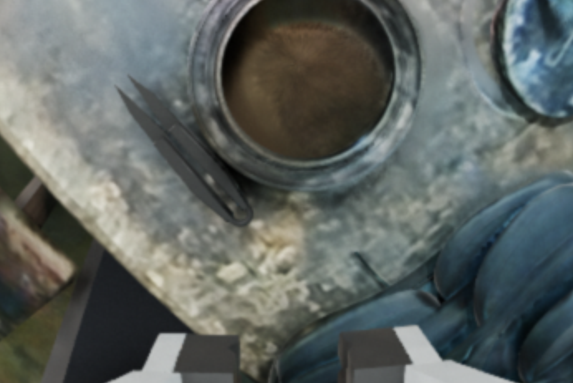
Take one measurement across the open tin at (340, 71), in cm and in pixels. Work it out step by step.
True size ≈ 10.9 cm
Opposite edges: (187, 71), (425, 71)
Size in pixels = 425 − 187 = 238 px
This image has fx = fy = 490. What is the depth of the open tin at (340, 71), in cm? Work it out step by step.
Depth = focal length × true size ÷ size in pixels = 490 × 10.9 ÷ 238 = 22.4 cm
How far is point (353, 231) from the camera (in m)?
0.293
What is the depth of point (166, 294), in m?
0.290
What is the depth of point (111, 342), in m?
0.423
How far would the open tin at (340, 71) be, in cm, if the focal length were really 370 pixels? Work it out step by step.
Depth = focal length × true size ÷ size in pixels = 370 × 10.9 ÷ 238 = 16.9 cm
